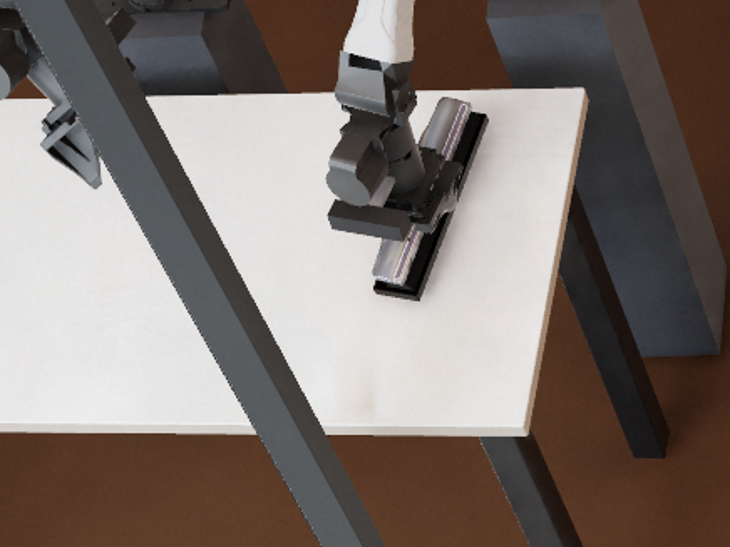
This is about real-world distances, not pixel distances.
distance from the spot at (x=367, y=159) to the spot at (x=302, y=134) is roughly 36 cm
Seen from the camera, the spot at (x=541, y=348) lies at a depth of 429 cm.
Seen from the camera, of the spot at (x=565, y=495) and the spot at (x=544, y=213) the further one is the spot at (x=565, y=495).
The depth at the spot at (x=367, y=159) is 418 cm.
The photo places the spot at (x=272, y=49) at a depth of 559 cm.
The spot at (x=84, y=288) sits 449 cm from the camera.
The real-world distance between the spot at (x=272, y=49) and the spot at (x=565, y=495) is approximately 93 cm.
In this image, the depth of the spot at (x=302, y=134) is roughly 453 cm.
